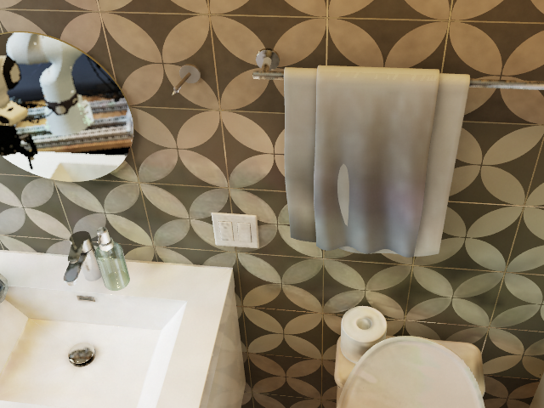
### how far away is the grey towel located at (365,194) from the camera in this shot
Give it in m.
1.4 metres.

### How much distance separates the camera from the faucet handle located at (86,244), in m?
Close to 1.7 metres.

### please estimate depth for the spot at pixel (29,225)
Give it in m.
About 1.8 metres from the camera.

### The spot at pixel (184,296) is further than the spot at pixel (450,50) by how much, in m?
My estimate is 0.5 metres.

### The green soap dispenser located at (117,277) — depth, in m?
About 1.7 metres from the camera.

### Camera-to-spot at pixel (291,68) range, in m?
It's about 1.3 metres away.

